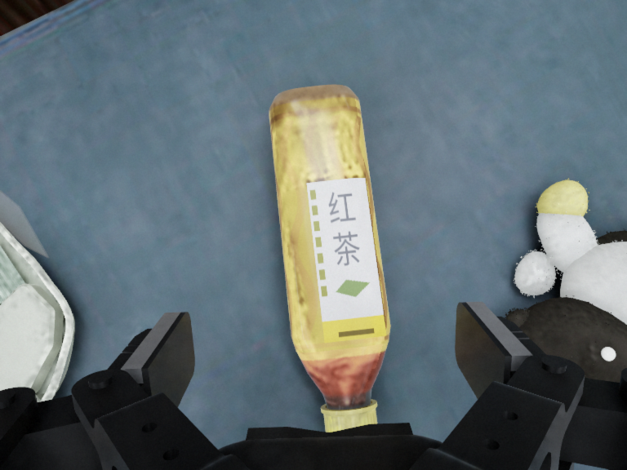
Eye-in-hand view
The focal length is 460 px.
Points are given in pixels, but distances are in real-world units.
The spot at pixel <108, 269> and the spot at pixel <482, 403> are 284mm apart.
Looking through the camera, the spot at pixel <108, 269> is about 309mm away.
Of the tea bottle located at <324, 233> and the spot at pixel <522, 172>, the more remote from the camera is the spot at pixel <522, 172>.
